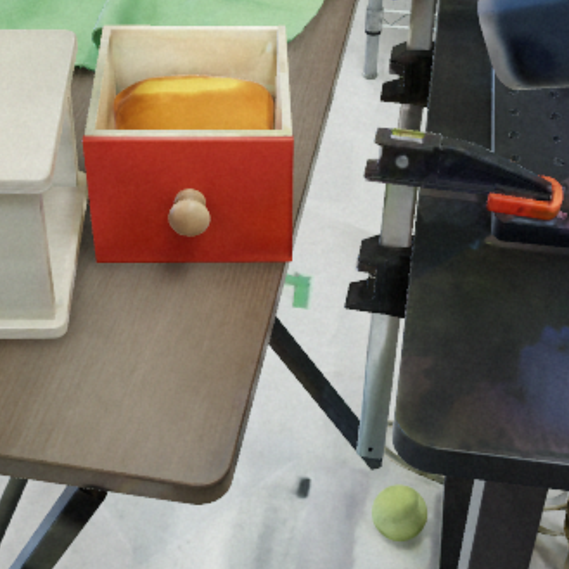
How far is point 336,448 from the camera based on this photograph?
1.547 m

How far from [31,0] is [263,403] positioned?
78.0cm

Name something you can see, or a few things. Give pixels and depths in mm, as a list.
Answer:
- wooden drawer (182,191): 683 mm
- tennis ball (396,511): 1397 mm

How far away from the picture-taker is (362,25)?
7.909 feet

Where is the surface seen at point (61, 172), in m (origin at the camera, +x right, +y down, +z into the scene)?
(-0.139, -0.070, 0.754)

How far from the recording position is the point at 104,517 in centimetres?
145.4

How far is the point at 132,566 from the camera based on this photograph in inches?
55.18

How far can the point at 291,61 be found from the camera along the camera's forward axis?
2.962ft

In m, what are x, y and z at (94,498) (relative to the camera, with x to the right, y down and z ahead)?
(-0.097, 0.109, 0.619)

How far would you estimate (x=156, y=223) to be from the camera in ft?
2.296

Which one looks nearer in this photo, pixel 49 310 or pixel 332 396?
pixel 49 310

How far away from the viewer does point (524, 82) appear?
0.296 meters

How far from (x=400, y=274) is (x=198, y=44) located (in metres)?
0.196

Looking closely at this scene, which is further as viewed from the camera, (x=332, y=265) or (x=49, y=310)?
(x=332, y=265)

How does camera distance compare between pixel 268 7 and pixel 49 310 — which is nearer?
pixel 49 310

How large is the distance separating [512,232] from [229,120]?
179mm

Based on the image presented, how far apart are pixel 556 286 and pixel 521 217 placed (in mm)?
47

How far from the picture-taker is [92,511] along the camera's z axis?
62.6 cm
